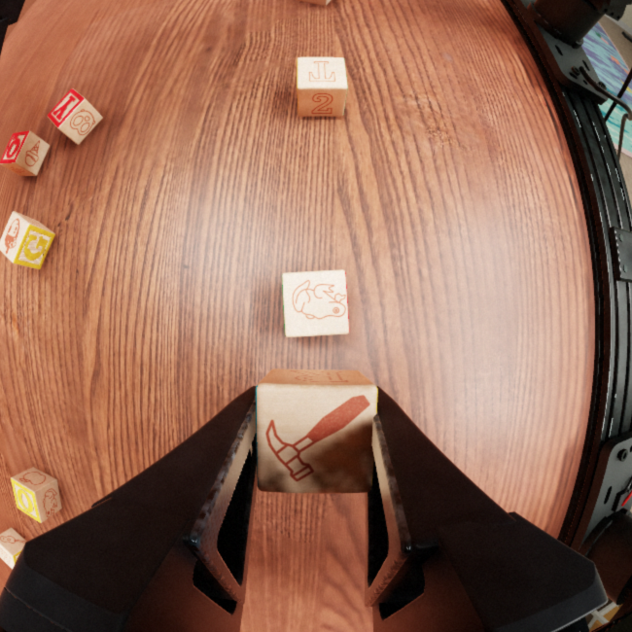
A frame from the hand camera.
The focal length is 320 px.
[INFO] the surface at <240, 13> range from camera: 182mm.
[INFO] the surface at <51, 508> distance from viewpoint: 149mm.
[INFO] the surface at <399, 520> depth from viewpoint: 38mm.
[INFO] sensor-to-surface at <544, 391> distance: 176mm.
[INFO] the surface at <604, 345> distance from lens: 171mm.
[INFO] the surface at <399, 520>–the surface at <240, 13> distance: 341mm.
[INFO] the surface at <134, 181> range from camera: 175mm.
